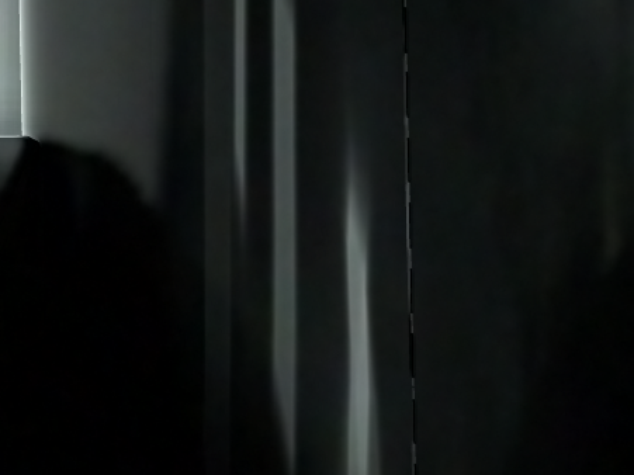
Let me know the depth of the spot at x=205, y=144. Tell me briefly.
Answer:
Approximately 62 millimetres.
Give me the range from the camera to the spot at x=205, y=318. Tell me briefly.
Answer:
Depth: 62 millimetres.
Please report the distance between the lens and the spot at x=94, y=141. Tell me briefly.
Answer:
The depth is 67 millimetres.
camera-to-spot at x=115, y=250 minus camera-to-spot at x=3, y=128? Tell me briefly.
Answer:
Something like -25 millimetres.
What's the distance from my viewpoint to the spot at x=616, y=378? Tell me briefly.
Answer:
Estimated at 62 millimetres.
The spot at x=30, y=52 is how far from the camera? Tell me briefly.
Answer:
The spot at x=30, y=52 sits about 72 millimetres away.
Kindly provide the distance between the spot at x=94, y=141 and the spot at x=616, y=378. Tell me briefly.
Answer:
Approximately 20 millimetres.
